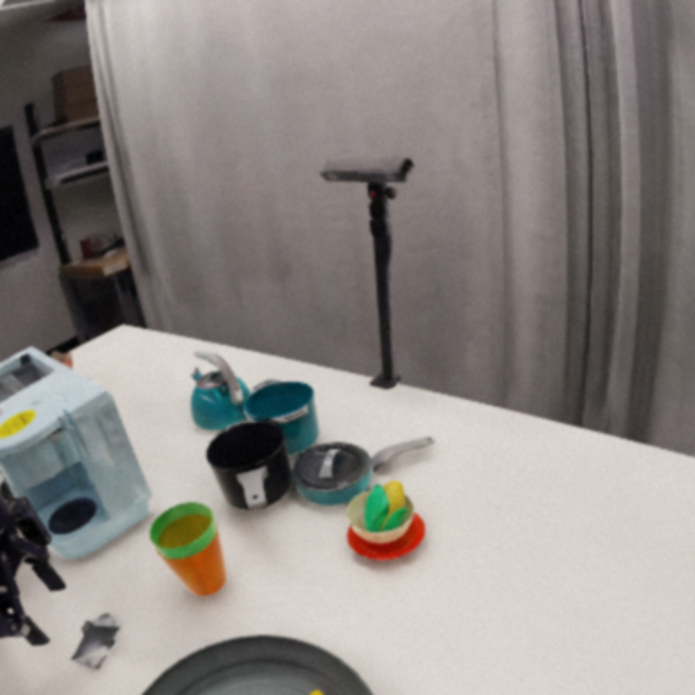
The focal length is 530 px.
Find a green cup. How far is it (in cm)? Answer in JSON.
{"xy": [177, 536], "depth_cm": 59.0}
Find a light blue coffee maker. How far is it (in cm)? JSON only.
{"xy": [46, 460], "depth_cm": 56.9}
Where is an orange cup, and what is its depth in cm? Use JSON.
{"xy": [202, 566], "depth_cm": 54.7}
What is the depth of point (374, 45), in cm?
108.4
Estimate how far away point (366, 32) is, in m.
1.069
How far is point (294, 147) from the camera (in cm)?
139.2
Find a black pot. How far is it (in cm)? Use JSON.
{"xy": [248, 471], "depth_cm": 66.6}
